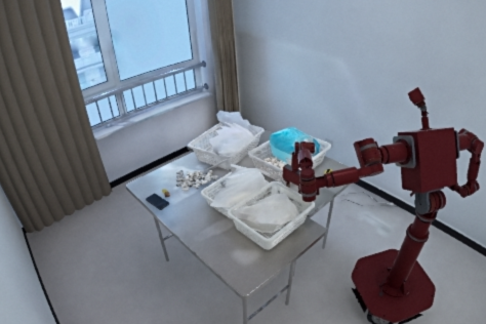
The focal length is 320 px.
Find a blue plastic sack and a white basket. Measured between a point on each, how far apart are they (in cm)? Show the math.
Blue plastic sack: pixel (285, 136), depth ≈ 204.7 cm
White basket: pixel (244, 226), depth ≈ 154.7 cm
Offset in the image plane ≈ 61.2 cm
Depth offset = 204.7 − 154.7 = 50.0 cm
Straight-line distance = √(offset in the image plane² + depth offset²) = √(61.2² + 50.0²) = 79.0 cm
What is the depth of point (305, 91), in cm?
313.1
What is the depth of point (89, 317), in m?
2.13
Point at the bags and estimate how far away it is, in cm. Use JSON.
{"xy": [272, 211], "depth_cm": 161.0}
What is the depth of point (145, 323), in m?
2.08
